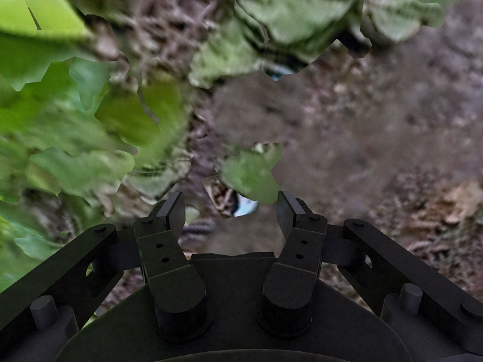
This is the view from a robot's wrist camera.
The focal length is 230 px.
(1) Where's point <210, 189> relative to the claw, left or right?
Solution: Measured against the claw, point <210, 189> lies left.
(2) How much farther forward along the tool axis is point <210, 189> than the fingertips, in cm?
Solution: The forward distance from the fingertips along the tool axis to point <210, 189> is 1.4 cm.
